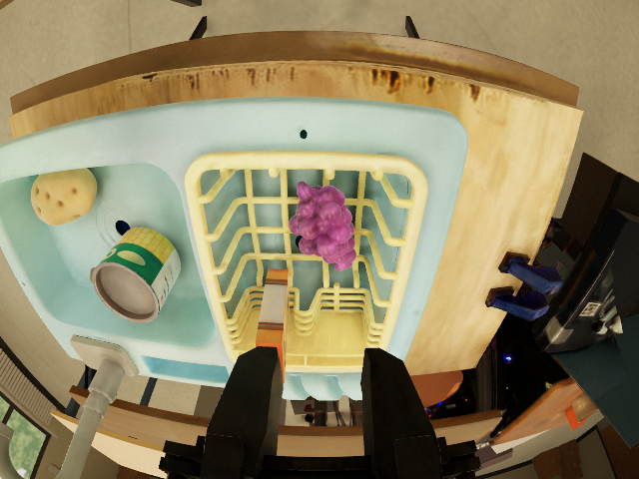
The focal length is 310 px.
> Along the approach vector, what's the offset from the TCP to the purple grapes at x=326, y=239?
about 8.9 centimeters
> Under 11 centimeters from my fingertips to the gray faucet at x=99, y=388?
no
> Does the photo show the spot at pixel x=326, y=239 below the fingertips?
no
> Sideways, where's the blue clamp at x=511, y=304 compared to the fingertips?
21.4 centimeters to the right
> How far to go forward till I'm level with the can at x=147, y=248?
about 11.4 centimeters
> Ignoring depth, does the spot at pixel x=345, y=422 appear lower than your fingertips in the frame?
yes
